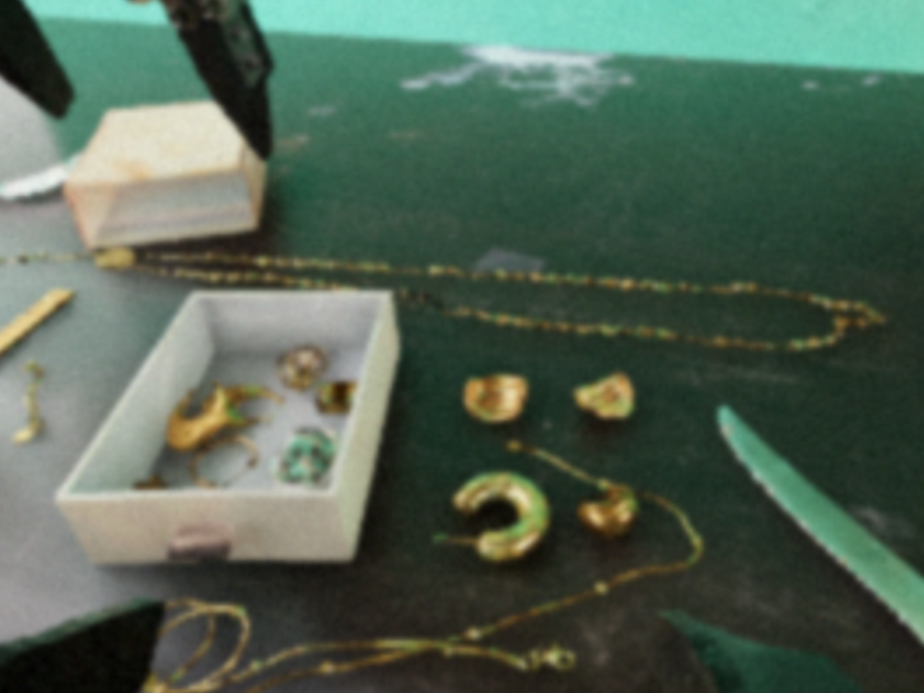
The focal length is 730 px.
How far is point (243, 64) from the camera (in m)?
0.223
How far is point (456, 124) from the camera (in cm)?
42.2
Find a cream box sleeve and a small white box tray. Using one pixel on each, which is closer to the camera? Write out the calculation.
Cream box sleeve: at (190, 152), depth: about 31.7 cm
Small white box tray: at (232, 526), depth: about 17.2 cm
Depths: 17.2 < 31.7
Closer: small white box tray
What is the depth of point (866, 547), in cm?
18.1
